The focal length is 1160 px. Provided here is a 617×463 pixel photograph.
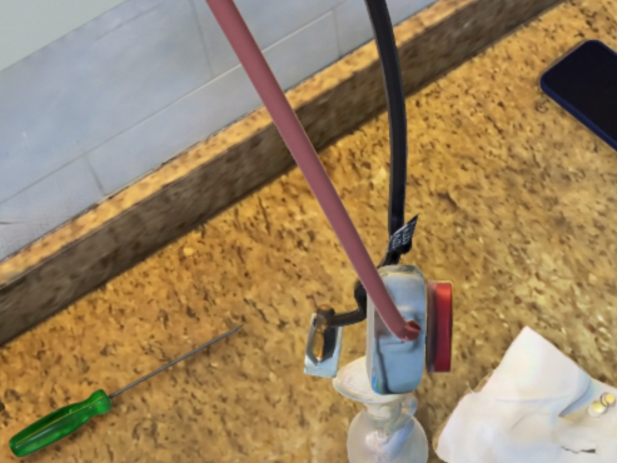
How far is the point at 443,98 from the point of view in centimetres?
107.8

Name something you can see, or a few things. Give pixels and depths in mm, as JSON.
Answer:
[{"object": "crumpled white paper", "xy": [504, 443], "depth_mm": 897}, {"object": "green screwdriver", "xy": [53, 427], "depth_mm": 925}, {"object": "dark blue smartphone", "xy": [605, 78], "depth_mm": 1056}]

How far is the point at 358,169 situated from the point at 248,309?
16.8 cm

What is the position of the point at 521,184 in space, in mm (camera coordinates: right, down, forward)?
(188, -41, 1021)

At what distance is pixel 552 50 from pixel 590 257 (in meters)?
0.225

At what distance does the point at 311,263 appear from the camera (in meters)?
1.002

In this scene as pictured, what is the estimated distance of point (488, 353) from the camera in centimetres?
94.2

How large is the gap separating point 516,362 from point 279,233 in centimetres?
23.9

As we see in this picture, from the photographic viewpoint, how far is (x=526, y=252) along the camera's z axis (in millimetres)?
986

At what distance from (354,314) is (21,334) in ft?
1.382

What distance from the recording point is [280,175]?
41.43 inches

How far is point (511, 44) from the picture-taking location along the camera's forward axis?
110.1cm

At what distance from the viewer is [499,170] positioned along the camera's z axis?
1.030 m

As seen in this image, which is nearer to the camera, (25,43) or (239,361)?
(25,43)

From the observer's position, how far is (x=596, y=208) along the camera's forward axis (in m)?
1.000

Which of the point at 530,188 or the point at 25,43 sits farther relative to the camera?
the point at 530,188

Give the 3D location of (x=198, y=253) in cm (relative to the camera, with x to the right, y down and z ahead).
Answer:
(-9.7, 1.9, 102.0)
